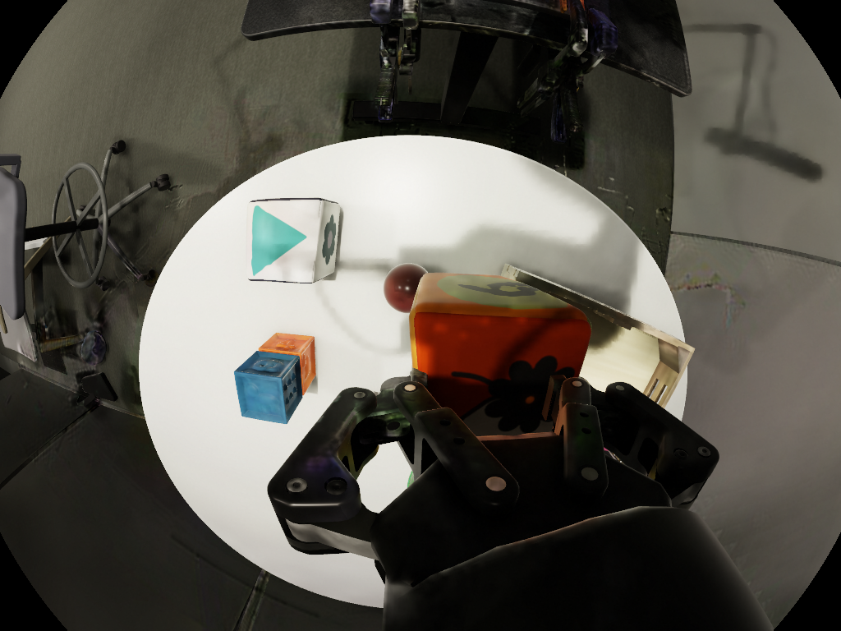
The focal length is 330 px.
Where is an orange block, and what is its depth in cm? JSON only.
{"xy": [288, 346], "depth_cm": 35.2}
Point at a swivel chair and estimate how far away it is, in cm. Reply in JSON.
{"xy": [79, 225], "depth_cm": 74.3}
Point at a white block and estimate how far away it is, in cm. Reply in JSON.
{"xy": [283, 245], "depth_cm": 27.7}
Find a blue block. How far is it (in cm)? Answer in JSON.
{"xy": [265, 371], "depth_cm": 29.7}
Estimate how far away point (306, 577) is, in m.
0.558
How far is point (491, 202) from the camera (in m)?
0.342
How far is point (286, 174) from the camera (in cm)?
33.0
